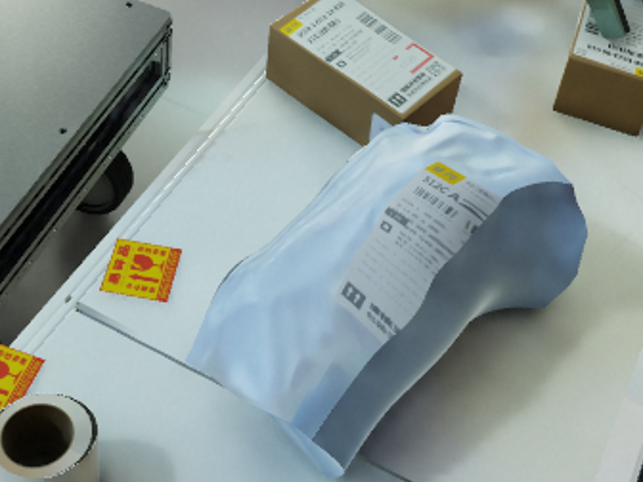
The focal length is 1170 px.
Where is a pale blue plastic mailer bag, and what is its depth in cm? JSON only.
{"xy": [335, 341], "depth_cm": 69.8}
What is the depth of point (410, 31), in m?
1.078
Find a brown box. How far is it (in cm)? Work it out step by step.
Pixel: (312, 56)
Edges: (326, 120), (392, 24)
Apparent size = sqrt((392 - 326)**2 + (120 - 24)**2) = 116 px
Physical size ~ 9.7 cm
Distance = focal length * physical size / apparent size = 1170 * 9.7 / 116 = 97.8 cm
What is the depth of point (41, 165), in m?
1.381
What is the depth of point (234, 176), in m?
0.921
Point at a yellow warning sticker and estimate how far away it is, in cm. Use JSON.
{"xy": [0, 373], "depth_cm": 76.8}
